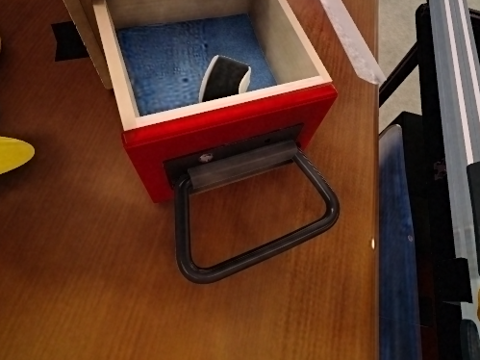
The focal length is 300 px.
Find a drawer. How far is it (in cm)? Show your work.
Position in the image: (169, 149)
Opposite edges: (122, 143), (337, 96)
Size in the image = √((337 - 122)² + (143 - 96)²) = 220 px
Real size ≈ 11.2 cm
Distance = focal length · real size / size in the image = 300 · 11.2 / 220 = 15.3 cm
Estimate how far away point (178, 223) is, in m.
0.160
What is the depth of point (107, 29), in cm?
15.9
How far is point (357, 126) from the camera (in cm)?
26.4
